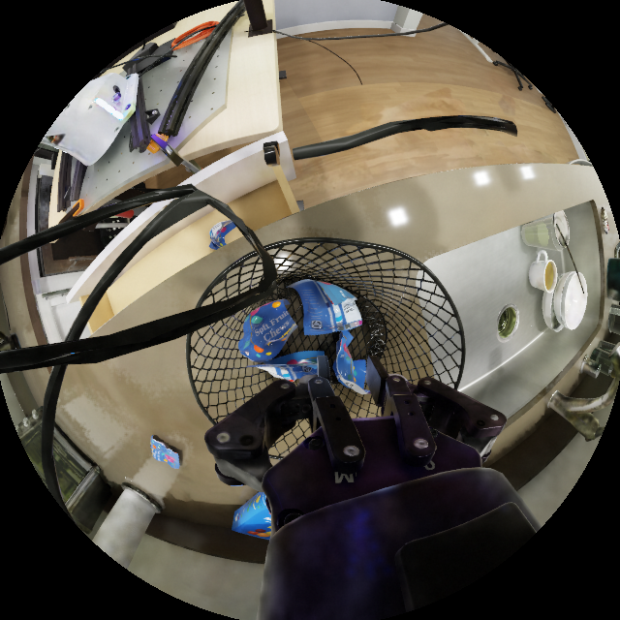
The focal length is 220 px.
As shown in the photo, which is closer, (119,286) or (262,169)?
(262,169)

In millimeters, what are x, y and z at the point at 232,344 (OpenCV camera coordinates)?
(-91, 41, 246)

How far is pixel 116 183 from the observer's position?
235 millimetres

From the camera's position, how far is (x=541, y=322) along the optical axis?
1.352ft

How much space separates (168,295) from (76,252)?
0.875 meters

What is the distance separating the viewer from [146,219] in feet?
0.843

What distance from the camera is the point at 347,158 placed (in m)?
1.003

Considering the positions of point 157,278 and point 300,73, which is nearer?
point 157,278

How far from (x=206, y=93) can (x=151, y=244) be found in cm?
31.0

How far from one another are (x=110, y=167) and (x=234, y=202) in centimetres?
28.2

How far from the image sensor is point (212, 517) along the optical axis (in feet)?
1.200

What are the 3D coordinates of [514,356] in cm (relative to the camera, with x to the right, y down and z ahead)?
(60.0, 13.8, 43.1)

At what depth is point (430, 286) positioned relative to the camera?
406mm

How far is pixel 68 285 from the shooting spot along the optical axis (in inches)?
18.47

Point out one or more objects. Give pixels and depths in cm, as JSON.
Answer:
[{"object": "black mesh bin", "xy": [354, 242], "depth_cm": 11.4}, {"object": "blue sachet", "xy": [350, 377], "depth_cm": 19.8}]

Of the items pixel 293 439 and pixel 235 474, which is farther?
pixel 293 439

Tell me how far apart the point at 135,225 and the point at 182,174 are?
3.829 ft

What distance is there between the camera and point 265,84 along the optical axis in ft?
0.692
